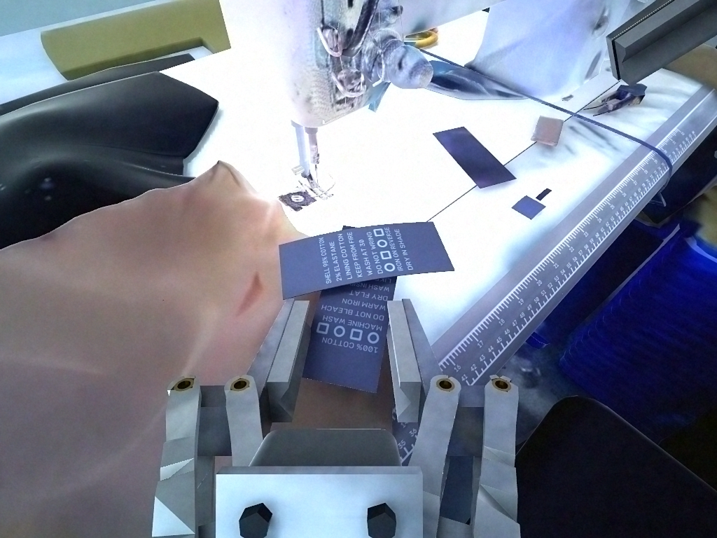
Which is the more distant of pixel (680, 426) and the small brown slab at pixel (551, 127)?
Pixel (680, 426).
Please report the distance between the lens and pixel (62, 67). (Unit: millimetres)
553 millimetres.
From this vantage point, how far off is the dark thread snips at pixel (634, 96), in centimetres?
41.0 centimetres.
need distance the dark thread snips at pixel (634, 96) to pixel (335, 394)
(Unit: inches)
18.6 inches.
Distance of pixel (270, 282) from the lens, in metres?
0.243 metres.
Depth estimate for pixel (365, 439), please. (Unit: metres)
0.060 metres.
